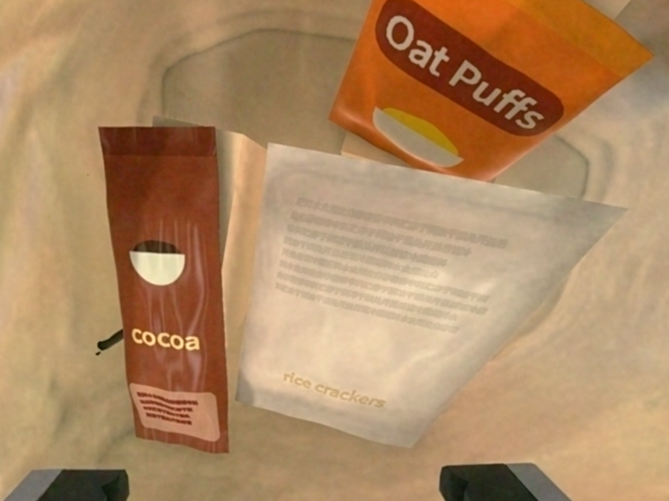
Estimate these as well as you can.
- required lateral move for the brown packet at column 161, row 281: Left.
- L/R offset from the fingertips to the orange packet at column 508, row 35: Right by 9 centimeters.
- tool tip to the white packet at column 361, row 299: 9 centimeters.
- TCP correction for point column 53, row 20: Left by 7 centimeters, then up by 11 centimeters.
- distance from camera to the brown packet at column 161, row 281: 18 centimeters.
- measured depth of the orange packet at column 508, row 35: 20 centimeters.
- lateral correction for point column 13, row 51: Left.
